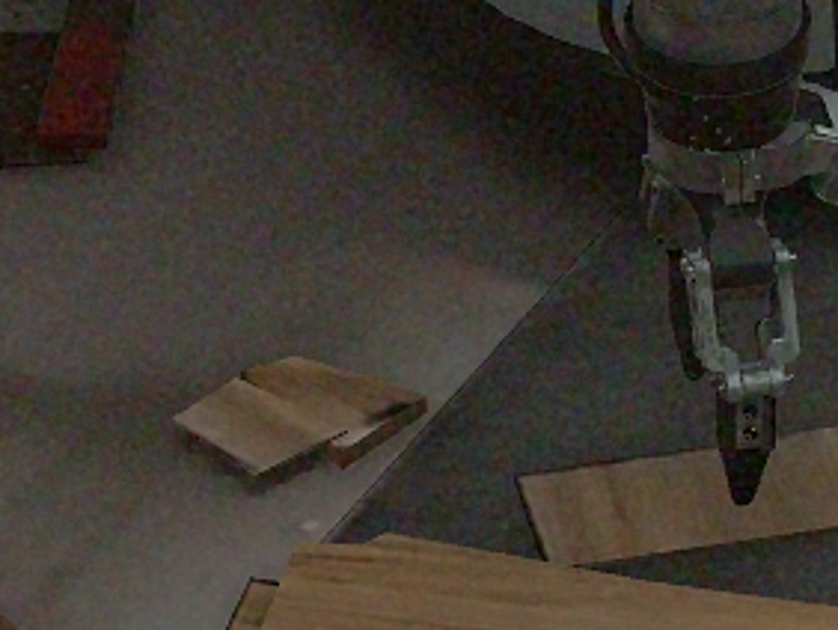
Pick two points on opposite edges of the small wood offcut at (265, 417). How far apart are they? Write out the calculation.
True span: about 10.0 cm
Edges: (178, 427), (427, 401)
Apparent span = sqrt((427 - 178)^2 + (427 - 401)^2) = 250 px
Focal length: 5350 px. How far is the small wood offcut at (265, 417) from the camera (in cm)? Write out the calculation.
Distance = focal length * true span / apparent span = 5350 * 10.0 / 250 = 214.0 cm
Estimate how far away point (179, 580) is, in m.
2.07
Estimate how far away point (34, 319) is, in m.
2.20
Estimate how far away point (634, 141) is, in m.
2.21
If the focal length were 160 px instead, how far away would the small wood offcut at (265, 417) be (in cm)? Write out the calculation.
Distance = focal length * true span / apparent span = 160 * 10.0 / 250 = 6.4 cm
